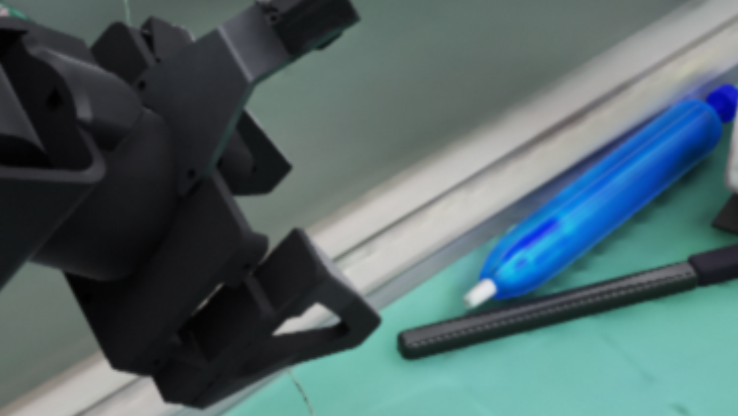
From this vantage point, how far off is the spot at pixel (172, 87)? Answer: Looks like 0.842 metres.
From this vantage point, how far off is the black stick brush near (644, 285)? Answer: Looks like 1.118 metres.
From this vantage point, how far off is the spot at pixel (402, 206)? Answer: Looks like 1.139 metres.
